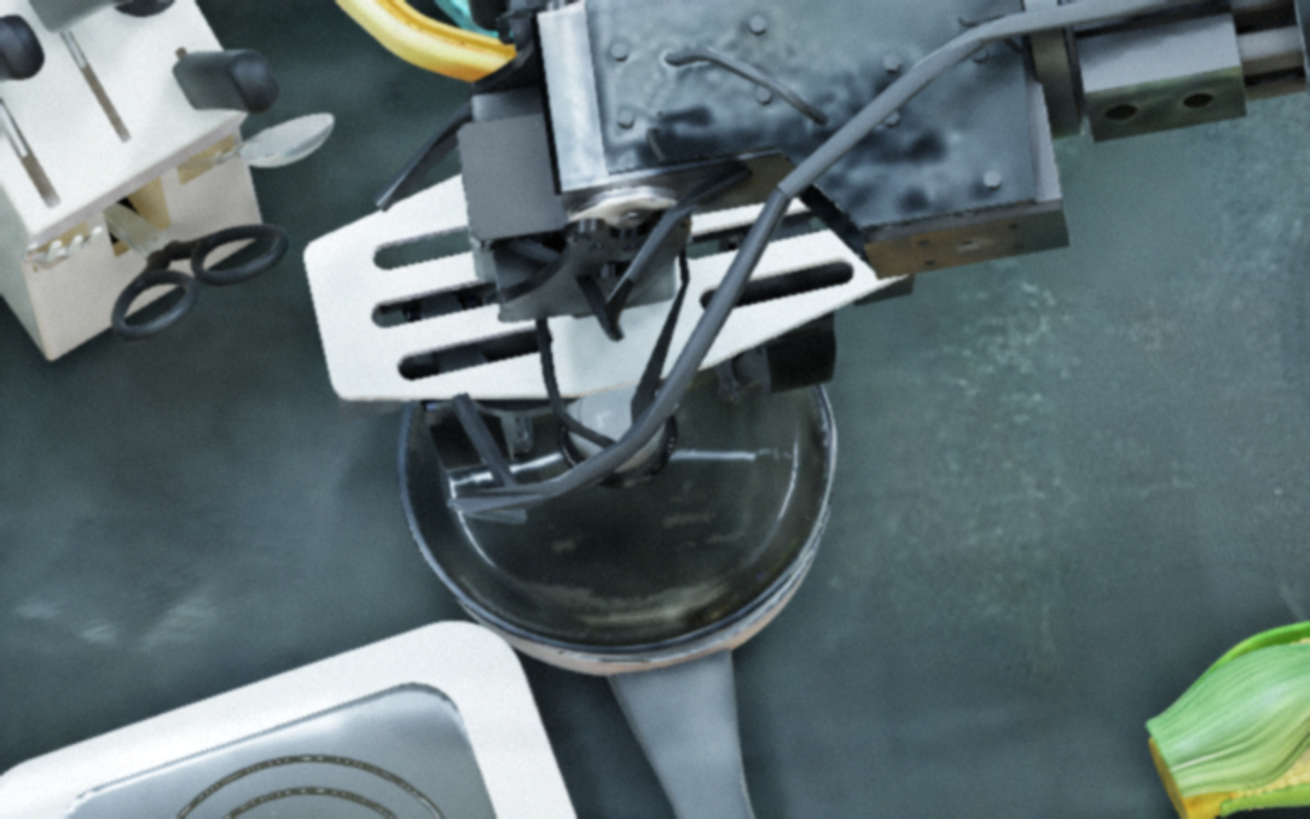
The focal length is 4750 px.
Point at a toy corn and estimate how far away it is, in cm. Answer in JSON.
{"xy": [1206, 731], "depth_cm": 126.6}
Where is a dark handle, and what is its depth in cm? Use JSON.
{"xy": [207, 81], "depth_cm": 124.2}
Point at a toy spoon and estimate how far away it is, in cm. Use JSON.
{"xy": [278, 145], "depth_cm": 130.2}
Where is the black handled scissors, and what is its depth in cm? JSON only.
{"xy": [133, 232], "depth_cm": 133.2}
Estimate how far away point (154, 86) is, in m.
1.27
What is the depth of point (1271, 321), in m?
1.36
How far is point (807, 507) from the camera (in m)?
1.29
